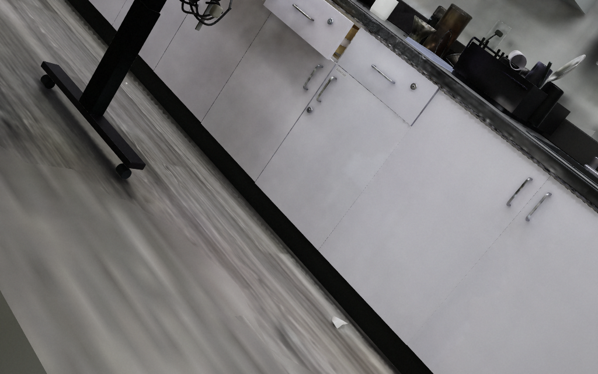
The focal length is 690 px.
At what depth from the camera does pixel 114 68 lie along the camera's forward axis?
7.523ft

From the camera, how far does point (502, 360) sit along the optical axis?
2094mm

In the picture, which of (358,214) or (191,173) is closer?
(358,214)

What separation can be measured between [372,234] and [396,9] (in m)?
1.205

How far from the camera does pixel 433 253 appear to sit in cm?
225.7

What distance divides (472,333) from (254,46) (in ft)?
4.578

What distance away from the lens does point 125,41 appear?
2272 mm

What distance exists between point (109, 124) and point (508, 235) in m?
1.366

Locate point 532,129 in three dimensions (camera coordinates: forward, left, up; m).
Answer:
(2.556, -0.860, 0.212)

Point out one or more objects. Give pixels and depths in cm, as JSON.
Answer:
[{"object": "flared container", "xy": [419, 31], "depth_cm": 266.9}, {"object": "black dish rack", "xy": [490, 85], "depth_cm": 233.6}, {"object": "black container", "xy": [553, 90], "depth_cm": 236.0}, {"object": "cabinet door", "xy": [296, 174], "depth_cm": 260.4}, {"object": "base door", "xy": [427, 249], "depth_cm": 227.1}]

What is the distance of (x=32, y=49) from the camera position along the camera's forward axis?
9.157 ft

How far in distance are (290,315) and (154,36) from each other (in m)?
1.549

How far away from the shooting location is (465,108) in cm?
226.3

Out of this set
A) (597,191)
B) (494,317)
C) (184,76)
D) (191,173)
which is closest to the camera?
(597,191)

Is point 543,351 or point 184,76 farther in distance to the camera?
point 184,76

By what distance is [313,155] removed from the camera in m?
2.569

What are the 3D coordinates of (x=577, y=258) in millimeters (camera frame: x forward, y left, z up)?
(2001, -804, -206)

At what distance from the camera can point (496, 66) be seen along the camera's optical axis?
7.648 feet
